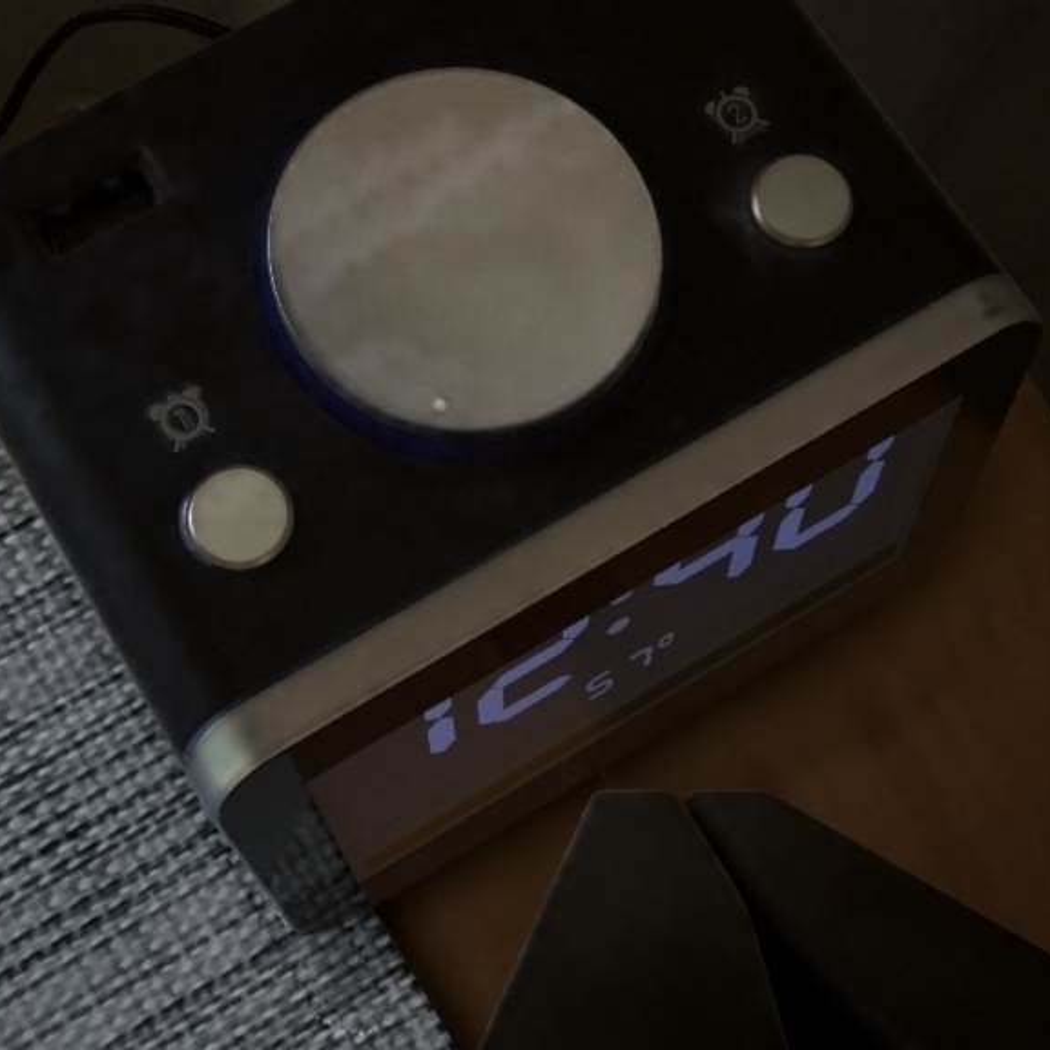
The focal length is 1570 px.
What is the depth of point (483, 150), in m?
0.157
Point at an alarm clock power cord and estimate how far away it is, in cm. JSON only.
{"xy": [128, 13], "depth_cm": 23.5}
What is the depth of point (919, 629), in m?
0.212
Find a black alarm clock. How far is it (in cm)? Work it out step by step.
Pixel: (491, 298)
Opposite edges: (82, 587), (898, 132)
Apparent size = sqrt((898 - 82)**2 + (587 - 132)**2) = 934 px
Real size ~ 9.4 cm
Depth = focal length * real size / apparent size = 1570 * 9.4 / 934 = 15.8 cm
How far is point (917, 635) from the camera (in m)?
0.211
